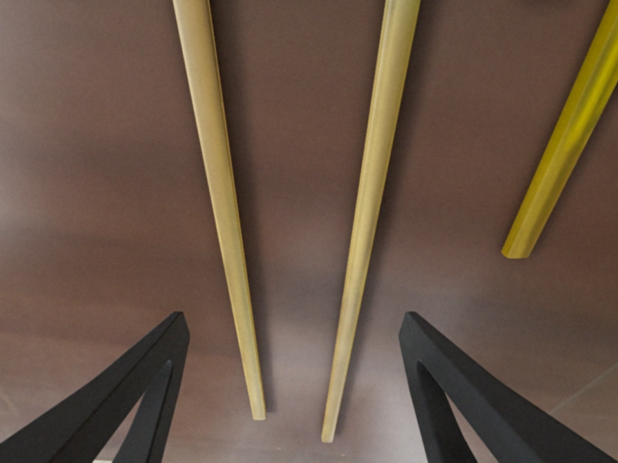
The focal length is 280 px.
Give the depth of pixel 300,180 relative to the camera. Round it. -> 9 cm.
In terms of distance from the camera, does pixel 208,227 exceed pixel 295,429? -> No.
What's the camera depth reading for pixel 559,110? Round it. -> 8 cm.
Compute the depth of pixel 167,401 in camera coordinates. Round it. -> 8 cm.
Could you estimate how far pixel 290,269 is from the camera? Round it. -> 11 cm.
Find the distance between pixel 403,209 and the camera. Round it. -> 10 cm.
Kindly provide the distance between pixel 208,227 and pixel 300,180. Round it. -> 4 cm.
